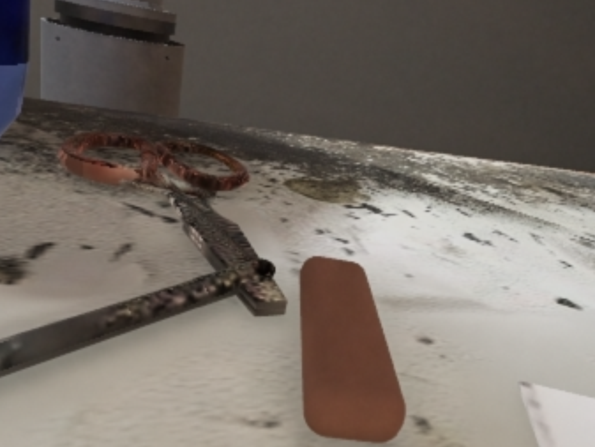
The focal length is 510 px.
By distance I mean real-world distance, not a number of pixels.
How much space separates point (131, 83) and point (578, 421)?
1.855ft

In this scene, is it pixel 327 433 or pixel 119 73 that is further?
pixel 119 73

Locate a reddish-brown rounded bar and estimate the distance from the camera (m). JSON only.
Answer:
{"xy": [373, 405], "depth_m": 0.111}

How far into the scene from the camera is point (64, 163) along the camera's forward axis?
0.248 metres

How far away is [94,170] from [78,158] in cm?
1.1

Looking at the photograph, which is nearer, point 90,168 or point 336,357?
point 336,357

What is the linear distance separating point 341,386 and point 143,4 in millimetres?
586

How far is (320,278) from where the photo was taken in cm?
16.2

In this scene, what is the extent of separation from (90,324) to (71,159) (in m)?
0.138

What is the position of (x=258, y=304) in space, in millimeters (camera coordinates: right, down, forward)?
(-12, 26, 159)

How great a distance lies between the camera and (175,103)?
65.0cm

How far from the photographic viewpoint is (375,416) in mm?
110

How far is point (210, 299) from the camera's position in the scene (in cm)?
15.9

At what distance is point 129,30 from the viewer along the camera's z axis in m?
0.585

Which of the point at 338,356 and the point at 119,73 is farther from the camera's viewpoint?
the point at 119,73

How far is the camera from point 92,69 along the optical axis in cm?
57.3

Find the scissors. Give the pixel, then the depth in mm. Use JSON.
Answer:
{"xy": [140, 177], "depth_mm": 247}

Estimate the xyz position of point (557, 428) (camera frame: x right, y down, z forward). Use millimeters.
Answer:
(69, 55, 130)

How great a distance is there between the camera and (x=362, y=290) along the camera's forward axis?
0.523ft

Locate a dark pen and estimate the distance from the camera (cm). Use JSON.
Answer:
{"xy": [142, 308], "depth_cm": 14.1}
